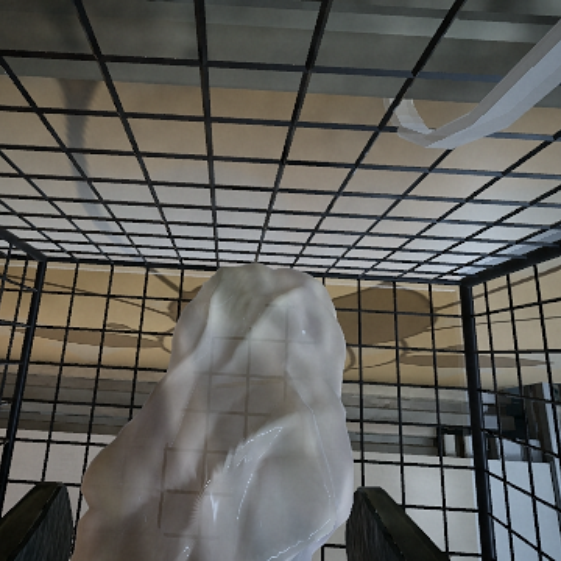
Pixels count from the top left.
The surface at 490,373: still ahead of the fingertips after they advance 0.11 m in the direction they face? yes
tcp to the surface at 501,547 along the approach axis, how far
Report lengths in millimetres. 169 mm
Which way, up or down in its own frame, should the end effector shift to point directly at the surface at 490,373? down
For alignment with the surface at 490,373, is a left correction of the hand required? no
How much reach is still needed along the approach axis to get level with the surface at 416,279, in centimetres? 4.8 cm
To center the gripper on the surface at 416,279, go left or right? right
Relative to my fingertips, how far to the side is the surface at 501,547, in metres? 0.233 m right
